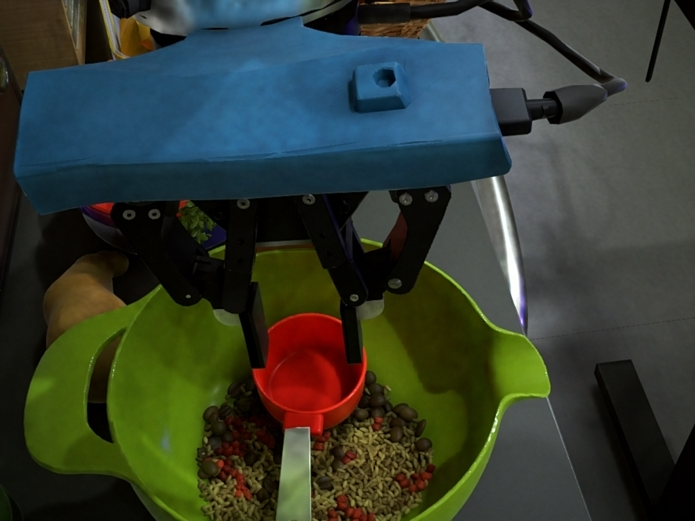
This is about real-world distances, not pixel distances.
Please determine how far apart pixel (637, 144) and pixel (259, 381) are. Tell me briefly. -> ~1659 mm
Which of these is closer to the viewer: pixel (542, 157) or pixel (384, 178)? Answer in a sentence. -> Pixel (384, 178) sits closer.
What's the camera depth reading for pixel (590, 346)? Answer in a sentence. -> It's 1643 mm away.
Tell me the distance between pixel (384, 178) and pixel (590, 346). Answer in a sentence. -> It comes to 1449 mm.
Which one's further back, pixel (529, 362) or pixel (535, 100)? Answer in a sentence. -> The more distant is pixel (529, 362).
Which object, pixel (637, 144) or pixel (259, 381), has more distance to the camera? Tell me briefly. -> Looks like pixel (637, 144).
